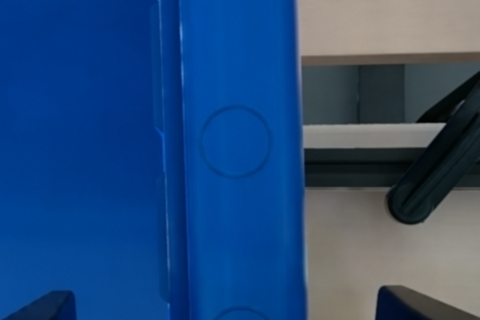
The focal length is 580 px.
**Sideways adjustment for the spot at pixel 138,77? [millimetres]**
Left 29 mm

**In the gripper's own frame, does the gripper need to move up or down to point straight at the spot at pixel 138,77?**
Up

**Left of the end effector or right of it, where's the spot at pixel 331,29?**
Right

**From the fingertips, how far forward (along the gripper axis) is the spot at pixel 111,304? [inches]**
About 6.6 in

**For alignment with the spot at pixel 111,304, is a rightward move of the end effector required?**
No

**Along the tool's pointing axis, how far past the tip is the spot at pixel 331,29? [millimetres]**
About 231 mm

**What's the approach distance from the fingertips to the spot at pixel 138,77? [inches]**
About 7.9 in

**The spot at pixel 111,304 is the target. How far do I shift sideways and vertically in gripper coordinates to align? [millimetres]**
Left 44 mm, down 88 mm

